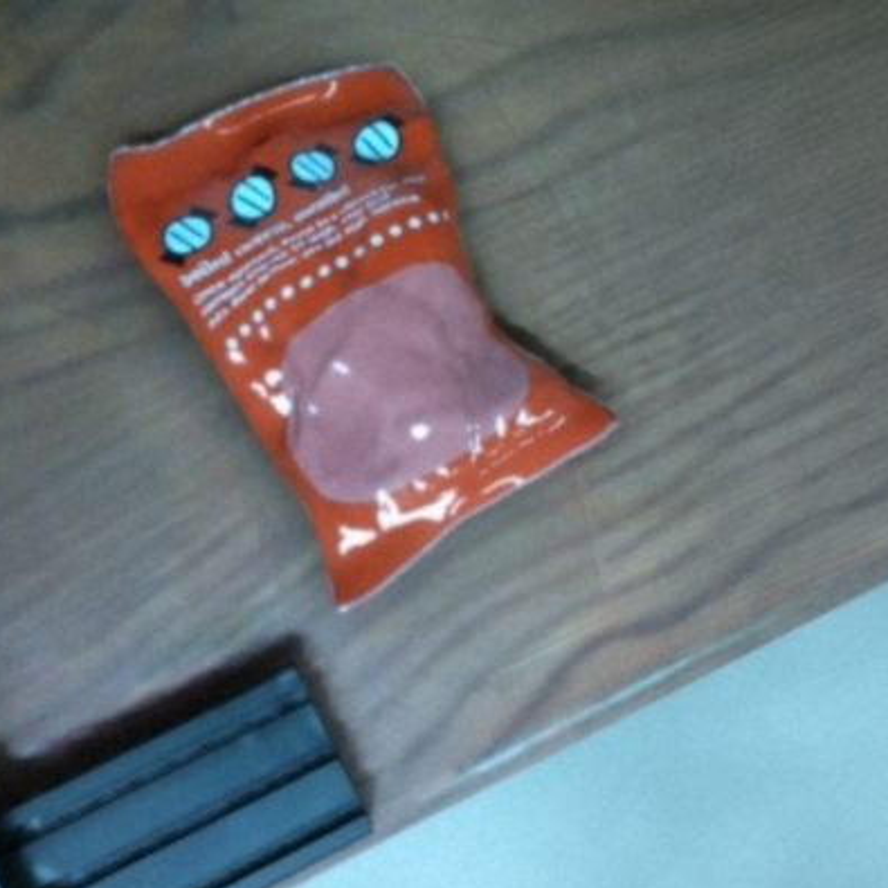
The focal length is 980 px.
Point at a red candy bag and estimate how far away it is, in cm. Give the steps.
Pixel: (284, 207)
Edges: (241, 101), (476, 513)
Span in pixels = √((476 - 241)² + (513 - 101)²) = 474 px
Real span ≈ 15.6 cm
Distance from the camera = focal length × real span / span in pixels = 980 × 15.6 / 474 = 32.3 cm
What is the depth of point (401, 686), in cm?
33.7
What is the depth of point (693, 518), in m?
0.351
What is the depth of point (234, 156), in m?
0.324
